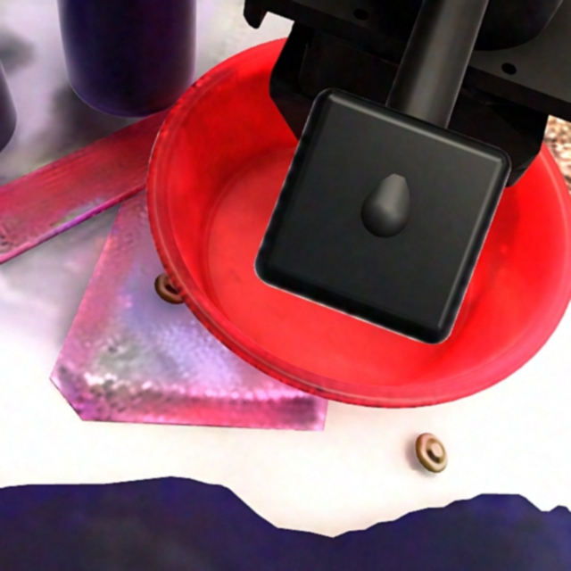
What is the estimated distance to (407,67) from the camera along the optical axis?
0.142 m

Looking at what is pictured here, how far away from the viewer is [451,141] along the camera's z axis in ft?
0.433

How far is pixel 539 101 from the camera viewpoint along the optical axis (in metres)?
0.171

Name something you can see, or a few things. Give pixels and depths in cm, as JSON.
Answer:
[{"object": "metal button", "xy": [431, 446], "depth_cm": 24.5}]

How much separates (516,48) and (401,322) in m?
0.089

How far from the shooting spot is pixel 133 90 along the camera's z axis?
284 millimetres

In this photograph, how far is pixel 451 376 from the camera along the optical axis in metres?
0.227

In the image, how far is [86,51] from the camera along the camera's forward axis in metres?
0.270

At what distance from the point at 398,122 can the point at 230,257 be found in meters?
0.150

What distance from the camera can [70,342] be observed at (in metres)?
0.249

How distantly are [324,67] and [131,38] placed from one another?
11.2cm

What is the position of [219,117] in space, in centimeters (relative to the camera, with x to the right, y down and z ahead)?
(-2.6, -6.6, 26.4)

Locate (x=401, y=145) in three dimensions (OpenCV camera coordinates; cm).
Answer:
(2.3, -2.7, 13.2)

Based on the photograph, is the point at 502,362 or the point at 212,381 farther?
the point at 212,381

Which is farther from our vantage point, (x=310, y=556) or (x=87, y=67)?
(x=87, y=67)

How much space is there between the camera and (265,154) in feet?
0.977

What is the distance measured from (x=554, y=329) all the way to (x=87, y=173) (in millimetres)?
192
